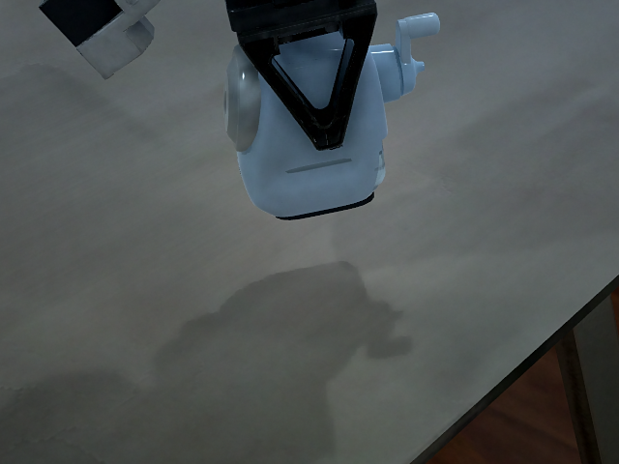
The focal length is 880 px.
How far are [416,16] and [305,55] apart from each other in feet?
0.196

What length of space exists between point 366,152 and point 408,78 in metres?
0.043

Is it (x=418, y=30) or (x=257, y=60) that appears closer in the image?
(x=257, y=60)

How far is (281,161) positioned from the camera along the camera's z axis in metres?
0.441

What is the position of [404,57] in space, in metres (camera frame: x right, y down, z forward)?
(0.048, -0.087, 0.436)

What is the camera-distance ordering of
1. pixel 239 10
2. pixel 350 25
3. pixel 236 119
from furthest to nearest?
pixel 236 119 → pixel 350 25 → pixel 239 10

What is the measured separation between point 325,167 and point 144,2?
12.0 centimetres

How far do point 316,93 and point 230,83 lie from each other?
1.70 inches

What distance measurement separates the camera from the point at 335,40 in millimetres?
427

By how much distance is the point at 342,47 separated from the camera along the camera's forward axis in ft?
1.373

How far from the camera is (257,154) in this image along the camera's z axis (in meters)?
0.436

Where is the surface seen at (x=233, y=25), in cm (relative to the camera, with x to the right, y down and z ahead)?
(-3.3, -8.9, 37.7)

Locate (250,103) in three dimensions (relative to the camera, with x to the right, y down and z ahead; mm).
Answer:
(-29, -62, 421)

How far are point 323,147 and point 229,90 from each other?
5.4cm

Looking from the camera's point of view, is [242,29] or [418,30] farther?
[418,30]

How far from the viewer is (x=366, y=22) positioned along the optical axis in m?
0.396

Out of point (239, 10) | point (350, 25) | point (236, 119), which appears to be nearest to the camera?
point (239, 10)

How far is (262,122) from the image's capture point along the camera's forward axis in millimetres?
426

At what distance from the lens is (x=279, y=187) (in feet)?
1.469

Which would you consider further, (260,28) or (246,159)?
(246,159)

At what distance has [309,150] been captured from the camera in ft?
1.441

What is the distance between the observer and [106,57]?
1.349 ft

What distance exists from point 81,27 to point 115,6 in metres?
0.019
